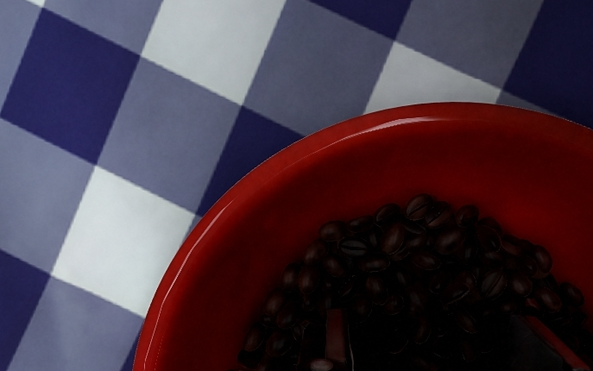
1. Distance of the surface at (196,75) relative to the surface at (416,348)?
12.0 cm
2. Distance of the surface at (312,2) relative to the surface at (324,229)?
8.0 cm
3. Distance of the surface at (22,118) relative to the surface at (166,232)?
6.7 cm
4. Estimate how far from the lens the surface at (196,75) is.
18.3 cm
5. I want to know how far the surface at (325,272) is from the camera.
16.7 cm
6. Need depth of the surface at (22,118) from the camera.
18.9 cm
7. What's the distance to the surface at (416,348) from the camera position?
16.2 cm
